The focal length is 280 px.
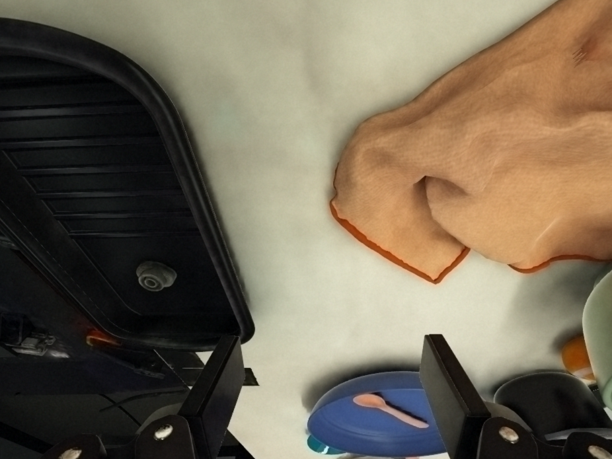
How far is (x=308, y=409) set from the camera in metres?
0.412

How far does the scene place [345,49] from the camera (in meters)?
0.157

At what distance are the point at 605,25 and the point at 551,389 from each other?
34.4 centimetres

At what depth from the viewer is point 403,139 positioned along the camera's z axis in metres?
0.141

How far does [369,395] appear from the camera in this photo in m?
0.355

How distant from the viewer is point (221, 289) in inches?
10.54

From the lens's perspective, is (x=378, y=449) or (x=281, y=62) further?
(x=378, y=449)

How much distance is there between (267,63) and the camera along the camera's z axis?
0.541 ft

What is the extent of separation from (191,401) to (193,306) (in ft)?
0.728

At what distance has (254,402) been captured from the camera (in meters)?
0.411

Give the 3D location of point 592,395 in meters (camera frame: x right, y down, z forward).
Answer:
(0.326, 0.190, 0.274)

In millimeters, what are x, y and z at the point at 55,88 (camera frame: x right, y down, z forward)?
(-138, -75, 183)

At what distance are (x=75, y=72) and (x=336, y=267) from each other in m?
0.194

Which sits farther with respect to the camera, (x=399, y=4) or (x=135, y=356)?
(x=135, y=356)

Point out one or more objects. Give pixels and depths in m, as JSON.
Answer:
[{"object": "utensil", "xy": [369, 402], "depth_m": 0.361}, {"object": "black ribbed tray", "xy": [75, 131], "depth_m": 0.195}, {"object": "small grey knob", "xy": [155, 272], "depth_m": 0.242}]

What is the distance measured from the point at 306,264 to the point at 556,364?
0.326 meters

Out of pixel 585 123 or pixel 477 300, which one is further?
pixel 477 300

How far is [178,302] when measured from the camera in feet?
0.931
